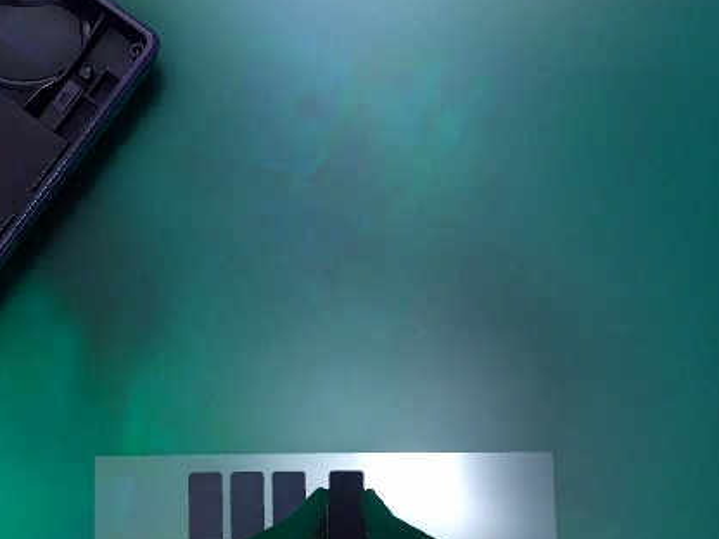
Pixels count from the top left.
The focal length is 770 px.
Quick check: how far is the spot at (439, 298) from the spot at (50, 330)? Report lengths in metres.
0.101
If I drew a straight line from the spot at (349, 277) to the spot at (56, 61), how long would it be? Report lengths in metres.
0.095
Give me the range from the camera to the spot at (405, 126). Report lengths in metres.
0.200
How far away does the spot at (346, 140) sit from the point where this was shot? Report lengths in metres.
0.200
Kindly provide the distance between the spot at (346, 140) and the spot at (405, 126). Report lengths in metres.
0.016
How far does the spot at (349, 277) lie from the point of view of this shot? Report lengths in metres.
0.197
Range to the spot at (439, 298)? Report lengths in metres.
0.197
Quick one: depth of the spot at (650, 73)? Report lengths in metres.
0.200
